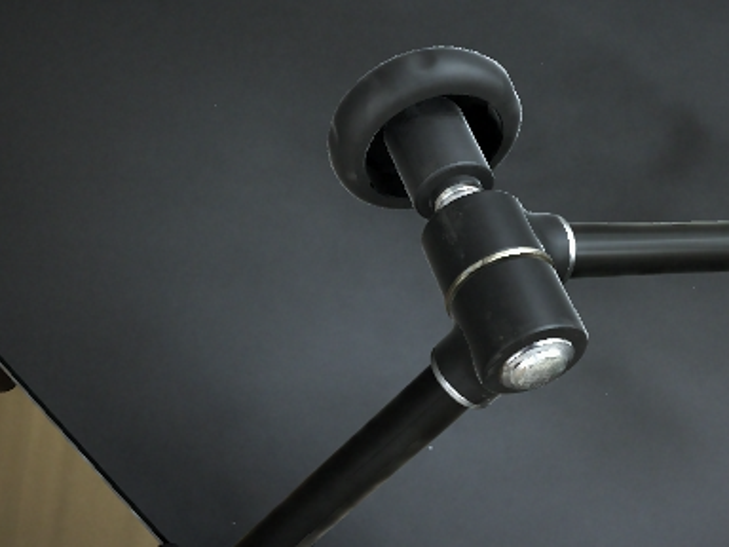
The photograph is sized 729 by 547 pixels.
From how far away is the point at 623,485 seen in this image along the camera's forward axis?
549mm

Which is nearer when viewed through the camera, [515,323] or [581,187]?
[515,323]

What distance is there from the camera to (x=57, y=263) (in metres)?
0.581

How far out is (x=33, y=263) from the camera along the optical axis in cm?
58.0

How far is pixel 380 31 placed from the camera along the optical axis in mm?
664

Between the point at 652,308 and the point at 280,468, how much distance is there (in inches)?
8.90

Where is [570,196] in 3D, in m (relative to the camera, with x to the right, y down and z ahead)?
(0.121, -0.045, 0.622)

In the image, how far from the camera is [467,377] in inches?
13.19

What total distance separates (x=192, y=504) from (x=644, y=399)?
244mm

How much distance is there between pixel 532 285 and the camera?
0.324 m

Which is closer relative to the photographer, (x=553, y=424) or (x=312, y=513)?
(x=312, y=513)

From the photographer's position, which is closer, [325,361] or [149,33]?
[325,361]

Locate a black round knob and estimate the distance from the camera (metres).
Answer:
[388,156], 0.402 metres

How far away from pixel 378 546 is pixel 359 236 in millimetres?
173

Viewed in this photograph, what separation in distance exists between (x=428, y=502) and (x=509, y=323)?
243 millimetres

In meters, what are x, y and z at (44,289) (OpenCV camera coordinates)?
(-0.171, 0.009, 0.574)

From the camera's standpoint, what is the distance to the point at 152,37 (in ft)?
2.130

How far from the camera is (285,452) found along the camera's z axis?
0.545 m
